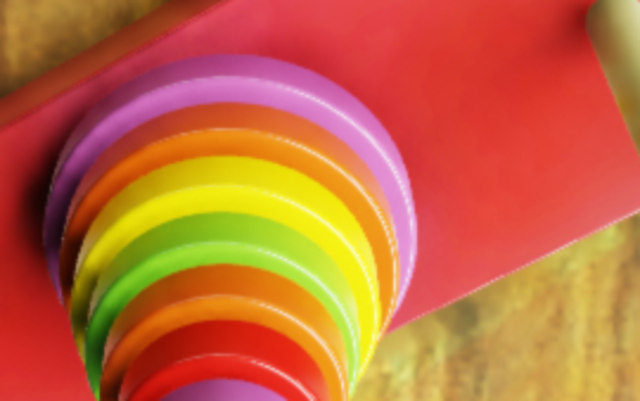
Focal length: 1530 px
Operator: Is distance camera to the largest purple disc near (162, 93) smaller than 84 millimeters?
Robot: no
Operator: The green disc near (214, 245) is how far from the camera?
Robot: Around 181 millimeters.
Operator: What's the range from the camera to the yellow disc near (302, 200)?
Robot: Approximately 189 millimeters.
